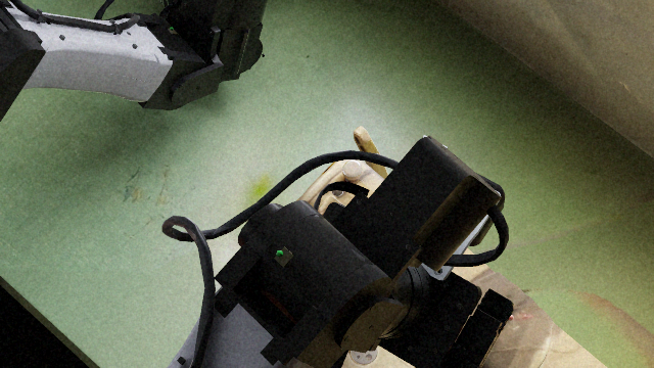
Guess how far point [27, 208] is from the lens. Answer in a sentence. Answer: Point [27, 208] appears at a camera distance of 1.46 m.
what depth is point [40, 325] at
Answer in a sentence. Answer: The photo places point [40, 325] at a depth of 2.22 m.
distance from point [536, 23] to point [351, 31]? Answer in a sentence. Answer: The real-world distance between point [536, 23] and point [351, 31] is approximately 0.19 m.
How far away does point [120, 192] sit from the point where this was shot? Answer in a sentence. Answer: By my estimate, point [120, 192] is 1.47 m from the camera.
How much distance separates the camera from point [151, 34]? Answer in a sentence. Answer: The z-distance from the camera to point [151, 34] is 1.39 m.
